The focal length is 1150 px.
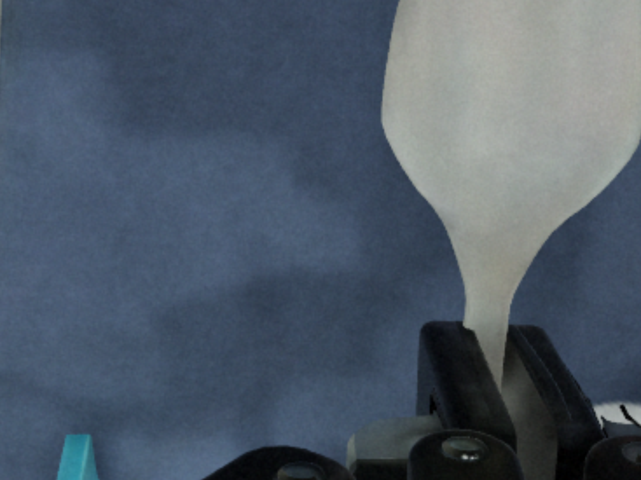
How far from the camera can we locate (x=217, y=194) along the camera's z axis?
0.232 meters

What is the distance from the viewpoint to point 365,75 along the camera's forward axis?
0.221m

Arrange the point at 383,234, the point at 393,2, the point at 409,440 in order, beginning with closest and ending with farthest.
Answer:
the point at 409,440 < the point at 393,2 < the point at 383,234

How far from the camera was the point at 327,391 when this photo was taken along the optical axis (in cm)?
26.3

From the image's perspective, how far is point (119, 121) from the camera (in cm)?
22.4

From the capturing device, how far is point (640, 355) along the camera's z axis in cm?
25.8

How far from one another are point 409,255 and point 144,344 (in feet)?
0.196

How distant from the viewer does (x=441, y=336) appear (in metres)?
0.161

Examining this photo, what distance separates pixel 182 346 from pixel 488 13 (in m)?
0.129

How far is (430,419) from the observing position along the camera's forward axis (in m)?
0.143

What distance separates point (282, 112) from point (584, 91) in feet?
0.300

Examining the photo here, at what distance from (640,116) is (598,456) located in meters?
0.046

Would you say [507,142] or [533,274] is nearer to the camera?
[507,142]

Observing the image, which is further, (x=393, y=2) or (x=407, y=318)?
(x=407, y=318)

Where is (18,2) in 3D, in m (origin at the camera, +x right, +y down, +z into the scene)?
(-0.055, -0.044, 0.208)

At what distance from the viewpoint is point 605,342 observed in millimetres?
258

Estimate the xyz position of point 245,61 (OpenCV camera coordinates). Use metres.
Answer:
(-0.014, -0.034, 0.218)

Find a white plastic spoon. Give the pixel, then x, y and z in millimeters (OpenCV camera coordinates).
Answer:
[470,63], at (18, -22, 142)
